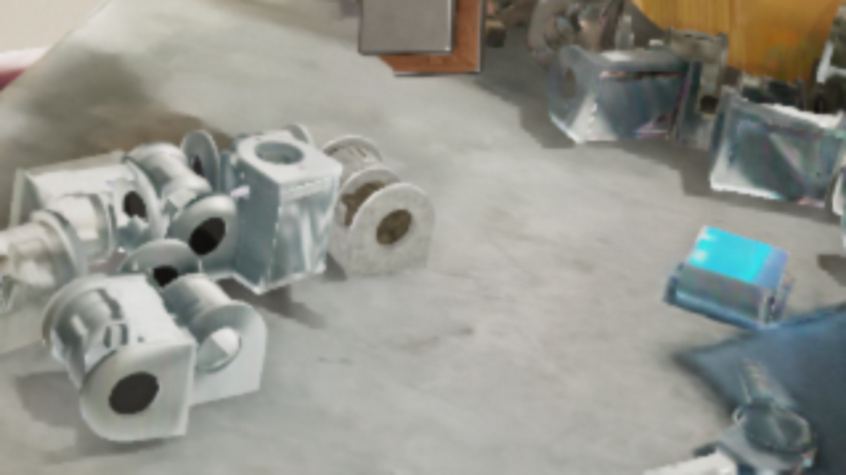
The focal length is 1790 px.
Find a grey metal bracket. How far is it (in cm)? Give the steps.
Pixel: (632, 94)
Opposite edges: (546, 95), (683, 90)
Size in pixels = √((683 - 546)² + (95 - 90)²) = 137 px
Real size ≈ 5.1 cm
Distance = focal length × real size / size in pixels = 1790 × 5.1 / 137 = 66.6 cm
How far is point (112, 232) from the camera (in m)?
0.52
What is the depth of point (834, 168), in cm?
64.0
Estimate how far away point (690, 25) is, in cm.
77.6
